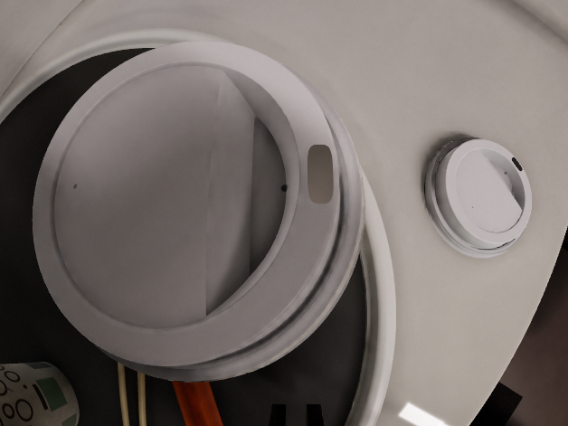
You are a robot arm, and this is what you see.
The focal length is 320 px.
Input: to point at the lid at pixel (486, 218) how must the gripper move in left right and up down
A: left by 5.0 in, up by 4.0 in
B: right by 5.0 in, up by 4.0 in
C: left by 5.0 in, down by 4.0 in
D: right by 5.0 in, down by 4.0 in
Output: B
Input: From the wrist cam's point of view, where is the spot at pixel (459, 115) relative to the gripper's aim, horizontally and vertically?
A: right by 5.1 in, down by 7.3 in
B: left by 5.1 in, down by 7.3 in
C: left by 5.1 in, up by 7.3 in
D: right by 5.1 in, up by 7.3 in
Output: D
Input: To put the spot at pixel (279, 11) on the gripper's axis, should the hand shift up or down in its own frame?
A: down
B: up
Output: B
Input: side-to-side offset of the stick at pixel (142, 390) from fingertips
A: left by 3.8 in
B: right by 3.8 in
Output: A
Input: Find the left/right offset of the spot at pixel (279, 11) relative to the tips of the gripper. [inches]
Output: Left by 0.6 in.
